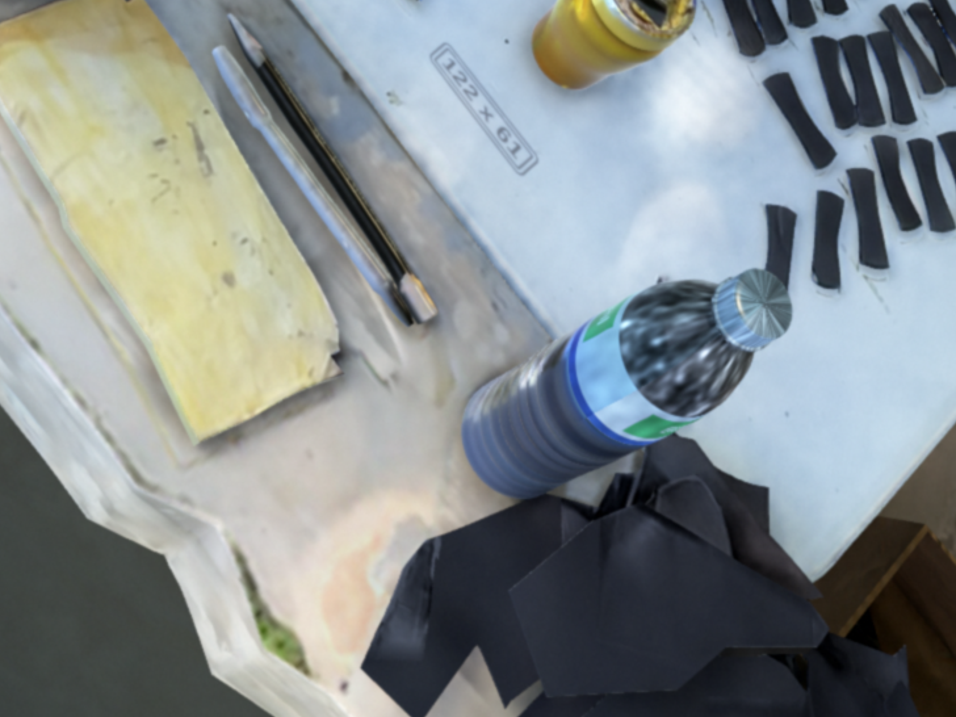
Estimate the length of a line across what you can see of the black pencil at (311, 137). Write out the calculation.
Actual size ≈ 16.9 cm
Edge pixels: (233, 16), (429, 319)
Apparent size = √((429 - 233)² + (319 - 16)²) = 361 px
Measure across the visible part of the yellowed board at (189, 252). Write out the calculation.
Actual size ≈ 20.5 cm
Edge pixels: (43, 4), (277, 402)
Apparent size = √((277 - 43)² + (402 - 4)²) = 462 px
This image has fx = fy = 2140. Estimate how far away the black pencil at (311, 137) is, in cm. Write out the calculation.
Depth = focal length × actual size / apparent size = 2140 × 16.9 / 361 = 100.2 cm
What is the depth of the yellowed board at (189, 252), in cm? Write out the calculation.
Depth = focal length × actual size / apparent size = 2140 × 20.5 / 462 = 95.0 cm
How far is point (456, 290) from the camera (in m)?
1.036
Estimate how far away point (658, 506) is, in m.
1.023
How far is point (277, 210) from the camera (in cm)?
99.4
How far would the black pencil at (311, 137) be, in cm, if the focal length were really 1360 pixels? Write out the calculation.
Depth = focal length × actual size / apparent size = 1360 × 16.9 / 361 = 63.7 cm
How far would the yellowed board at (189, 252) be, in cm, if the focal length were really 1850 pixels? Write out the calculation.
Depth = focal length × actual size / apparent size = 1850 × 20.5 / 462 = 82.1 cm
